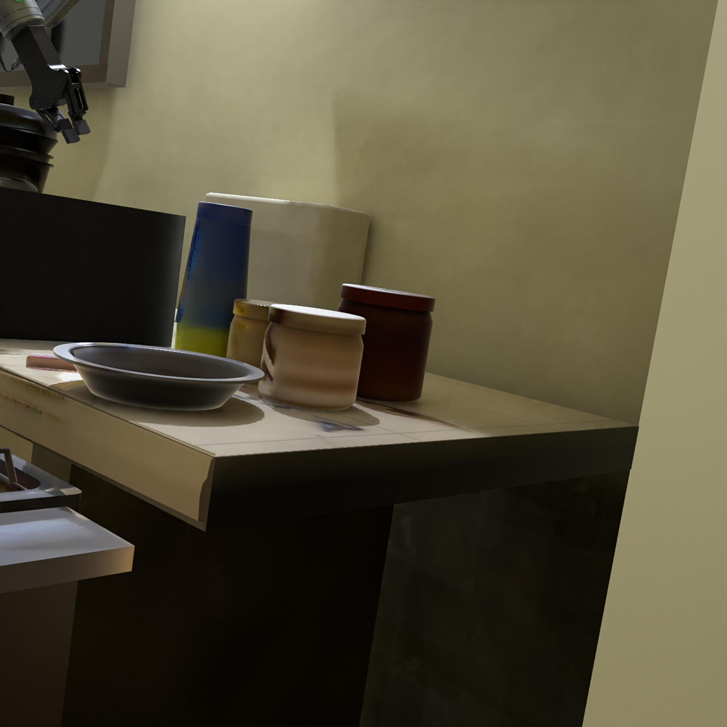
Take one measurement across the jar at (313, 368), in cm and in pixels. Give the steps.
Actual span ≈ 10.7 cm
Edges: (261, 360), (358, 375)
Span in pixels = sqrt((358 - 261)^2 + (375 - 360)^2) = 98 px
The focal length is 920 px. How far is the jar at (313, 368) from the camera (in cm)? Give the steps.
Distance from the camera = focal length * actual span / span in pixels = 920 * 10.7 / 98 = 100.4 cm
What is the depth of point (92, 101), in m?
2.185
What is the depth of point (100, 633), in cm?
115.0
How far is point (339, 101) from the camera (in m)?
1.624
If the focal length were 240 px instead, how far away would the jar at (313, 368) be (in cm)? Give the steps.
Distance from the camera = focal length * actual span / span in pixels = 240 * 10.7 / 98 = 26.2 cm
